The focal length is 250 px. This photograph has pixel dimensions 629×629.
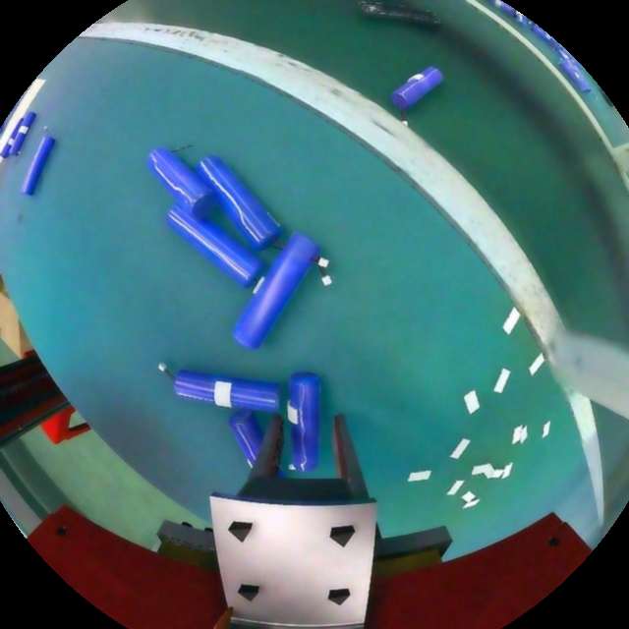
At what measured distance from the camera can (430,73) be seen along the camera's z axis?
0.131 m

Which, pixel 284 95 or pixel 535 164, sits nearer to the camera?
pixel 284 95

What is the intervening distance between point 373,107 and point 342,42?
0.129 metres

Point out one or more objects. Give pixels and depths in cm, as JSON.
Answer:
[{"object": "stickered blue cylinder", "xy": [303, 449], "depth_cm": 14.0}]

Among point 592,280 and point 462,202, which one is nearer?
point 462,202

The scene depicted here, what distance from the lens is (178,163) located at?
115mm

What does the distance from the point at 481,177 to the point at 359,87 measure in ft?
0.431

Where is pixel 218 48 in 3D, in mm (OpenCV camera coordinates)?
(-82, -228, 117)

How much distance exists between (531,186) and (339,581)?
307mm

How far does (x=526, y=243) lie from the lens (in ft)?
0.558

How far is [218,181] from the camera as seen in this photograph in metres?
0.118

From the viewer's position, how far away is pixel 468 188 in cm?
13.6

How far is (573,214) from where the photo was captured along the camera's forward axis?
6.46 inches

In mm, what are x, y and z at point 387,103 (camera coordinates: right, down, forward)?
(62, -179, 155)

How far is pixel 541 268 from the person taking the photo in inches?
6.82

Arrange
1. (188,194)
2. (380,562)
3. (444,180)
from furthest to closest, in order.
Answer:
(444,180), (188,194), (380,562)

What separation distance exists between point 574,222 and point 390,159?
0.256 meters

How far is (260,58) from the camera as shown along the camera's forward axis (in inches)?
4.74
